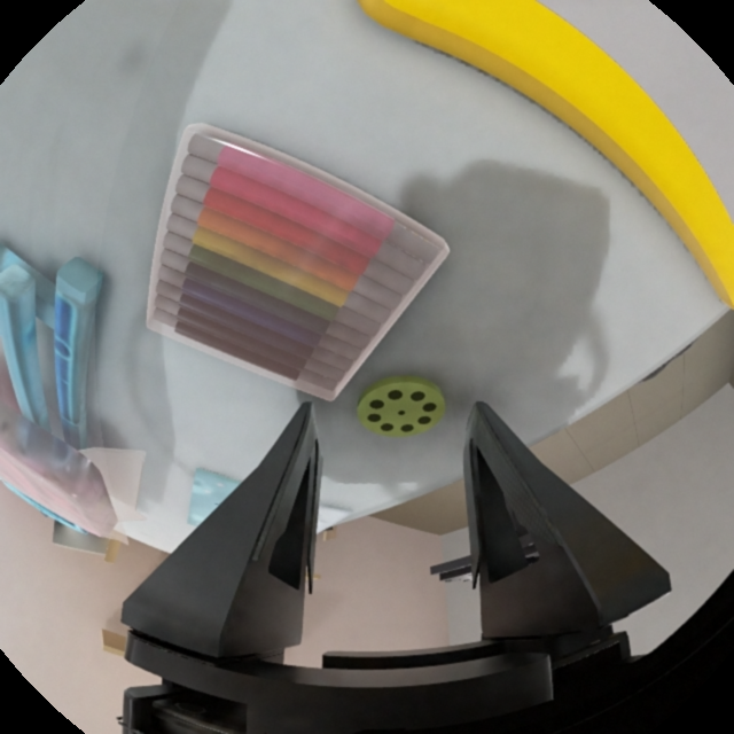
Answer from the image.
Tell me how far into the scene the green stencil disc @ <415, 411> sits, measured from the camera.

I'd estimate 10.8 cm.

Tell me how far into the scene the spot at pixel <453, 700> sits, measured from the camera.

I'd estimate 2.5 cm.

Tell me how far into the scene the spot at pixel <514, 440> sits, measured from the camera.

I'd estimate 8.1 cm.

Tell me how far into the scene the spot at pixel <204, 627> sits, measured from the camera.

I'd estimate 3.3 cm.

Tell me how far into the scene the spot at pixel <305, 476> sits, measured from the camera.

I'd estimate 9.6 cm.

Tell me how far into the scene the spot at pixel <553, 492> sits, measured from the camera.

I'd estimate 6.0 cm.

